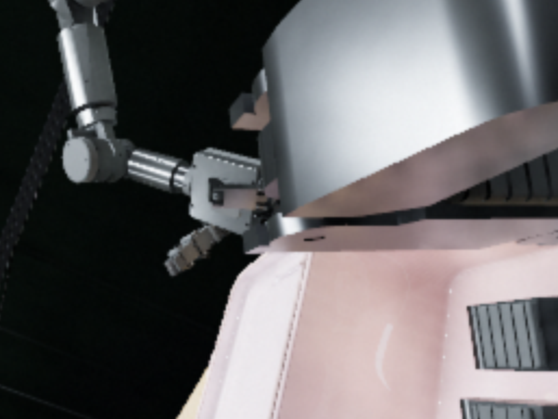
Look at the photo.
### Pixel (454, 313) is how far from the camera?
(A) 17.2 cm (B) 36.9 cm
B

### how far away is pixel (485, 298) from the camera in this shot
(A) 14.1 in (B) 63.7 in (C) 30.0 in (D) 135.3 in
A

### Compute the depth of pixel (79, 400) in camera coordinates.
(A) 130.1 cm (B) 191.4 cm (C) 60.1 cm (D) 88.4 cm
A

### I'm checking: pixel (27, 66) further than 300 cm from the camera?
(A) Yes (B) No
B

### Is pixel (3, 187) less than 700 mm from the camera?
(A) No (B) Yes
A

